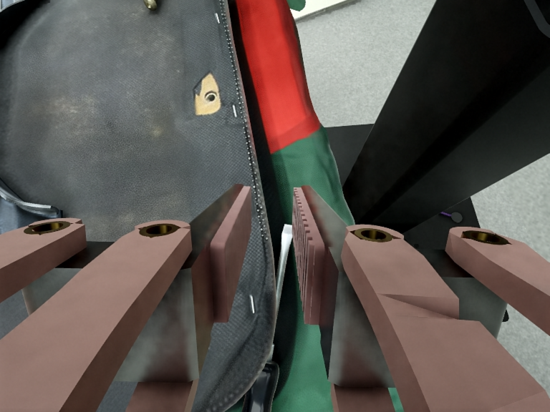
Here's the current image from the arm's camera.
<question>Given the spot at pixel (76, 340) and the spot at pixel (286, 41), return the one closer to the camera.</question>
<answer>the spot at pixel (76, 340)</answer>
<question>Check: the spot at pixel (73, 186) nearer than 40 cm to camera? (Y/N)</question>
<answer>Y</answer>
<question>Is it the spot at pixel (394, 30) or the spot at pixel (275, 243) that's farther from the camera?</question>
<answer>the spot at pixel (394, 30)</answer>
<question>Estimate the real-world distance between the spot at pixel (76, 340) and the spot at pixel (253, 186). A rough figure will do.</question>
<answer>about 16 cm</answer>
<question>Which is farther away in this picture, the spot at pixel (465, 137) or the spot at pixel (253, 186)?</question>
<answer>the spot at pixel (465, 137)</answer>
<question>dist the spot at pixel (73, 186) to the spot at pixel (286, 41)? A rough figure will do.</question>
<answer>about 25 cm</answer>
